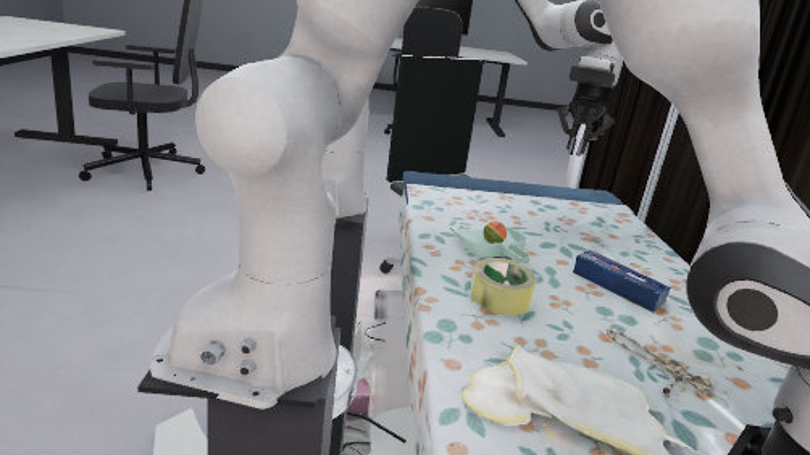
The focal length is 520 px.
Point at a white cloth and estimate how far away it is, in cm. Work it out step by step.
Location: (554, 391)
Opposite edges: (473, 374), (666, 433)
Span in the image = √((666 − 473)² + (433 − 374)²) = 202 px
Actual span ≈ 23.9 cm
Depth = focal length × actual span / span in the image = 520 × 23.9 / 202 = 61.5 cm
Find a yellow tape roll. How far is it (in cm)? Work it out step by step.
Location: (505, 292)
Opposite edges: (472, 280), (533, 292)
Span in the image = √((533 − 472)² + (292 − 280)²) = 62 px
Actual span ≈ 10.0 cm
Depth = focal length × actual span / span in the image = 520 × 10.0 / 62 = 83.9 cm
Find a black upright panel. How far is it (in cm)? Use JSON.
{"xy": [442, 105], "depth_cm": 220.2}
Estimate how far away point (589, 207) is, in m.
1.368
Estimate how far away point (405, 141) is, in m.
2.150
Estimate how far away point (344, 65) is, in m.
0.561
